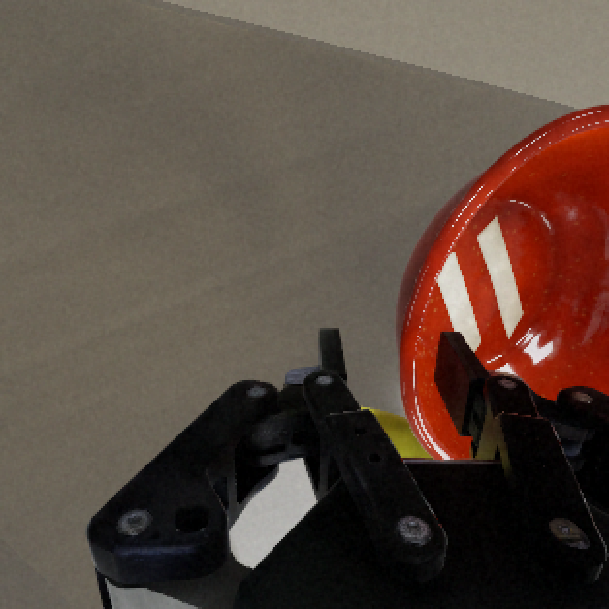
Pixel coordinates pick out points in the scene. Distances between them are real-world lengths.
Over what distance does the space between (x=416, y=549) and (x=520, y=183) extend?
188 millimetres

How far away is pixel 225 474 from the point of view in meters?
0.098

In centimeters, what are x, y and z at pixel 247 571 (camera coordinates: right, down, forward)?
(-0.9, 4.9, 7.5)

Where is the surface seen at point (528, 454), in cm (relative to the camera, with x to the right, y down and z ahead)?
(4.7, 3.2, 8.6)

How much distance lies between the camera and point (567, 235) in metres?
0.228

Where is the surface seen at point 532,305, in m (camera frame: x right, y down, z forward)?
(0.130, 0.005, 0.243)

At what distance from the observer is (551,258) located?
0.777 feet

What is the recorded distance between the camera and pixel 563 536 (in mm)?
67

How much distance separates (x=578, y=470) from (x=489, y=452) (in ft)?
0.113

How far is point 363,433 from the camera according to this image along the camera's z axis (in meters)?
0.094

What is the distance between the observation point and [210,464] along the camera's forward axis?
9.1 cm

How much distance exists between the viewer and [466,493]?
84 mm

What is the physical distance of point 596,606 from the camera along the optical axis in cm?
6.1

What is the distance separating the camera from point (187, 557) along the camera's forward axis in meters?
0.071
